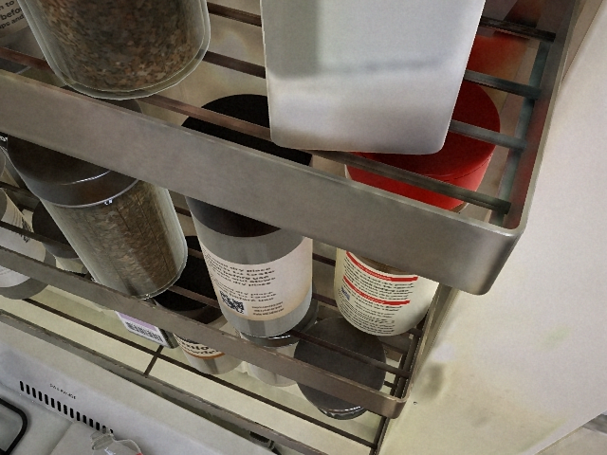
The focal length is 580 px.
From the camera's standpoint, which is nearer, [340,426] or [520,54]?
[520,54]

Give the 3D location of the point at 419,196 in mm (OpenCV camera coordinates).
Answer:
(32, -9, 161)

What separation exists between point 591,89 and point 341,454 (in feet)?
1.768

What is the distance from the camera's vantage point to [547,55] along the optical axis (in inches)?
6.36

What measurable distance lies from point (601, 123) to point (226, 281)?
0.127 metres

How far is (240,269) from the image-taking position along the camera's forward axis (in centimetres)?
19.3

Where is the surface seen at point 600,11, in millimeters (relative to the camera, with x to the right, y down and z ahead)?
(65, -47, 126)

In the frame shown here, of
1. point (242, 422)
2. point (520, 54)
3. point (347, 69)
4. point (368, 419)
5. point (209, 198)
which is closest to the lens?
point (347, 69)

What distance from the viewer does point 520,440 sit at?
35.4 cm

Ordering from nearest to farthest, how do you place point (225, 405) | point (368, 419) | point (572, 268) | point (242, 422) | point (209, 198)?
1. point (209, 198)
2. point (572, 268)
3. point (242, 422)
4. point (368, 419)
5. point (225, 405)

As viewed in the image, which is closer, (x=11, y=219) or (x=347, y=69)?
(x=347, y=69)

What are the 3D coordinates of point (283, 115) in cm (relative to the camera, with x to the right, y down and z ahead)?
(-0.4, -2.5, 12.6)

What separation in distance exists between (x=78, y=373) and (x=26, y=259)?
22.34 inches

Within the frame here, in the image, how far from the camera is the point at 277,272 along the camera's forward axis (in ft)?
0.649

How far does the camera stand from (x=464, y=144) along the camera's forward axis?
15.8cm

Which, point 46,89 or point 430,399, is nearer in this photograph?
point 46,89

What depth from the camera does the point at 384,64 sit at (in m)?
0.113

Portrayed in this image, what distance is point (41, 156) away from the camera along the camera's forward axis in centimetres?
18.4

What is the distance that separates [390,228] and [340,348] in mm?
137

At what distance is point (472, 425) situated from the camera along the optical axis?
0.366 metres

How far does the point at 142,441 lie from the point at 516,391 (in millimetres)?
594

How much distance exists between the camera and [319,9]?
10.3 centimetres

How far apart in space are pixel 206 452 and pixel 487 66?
654mm
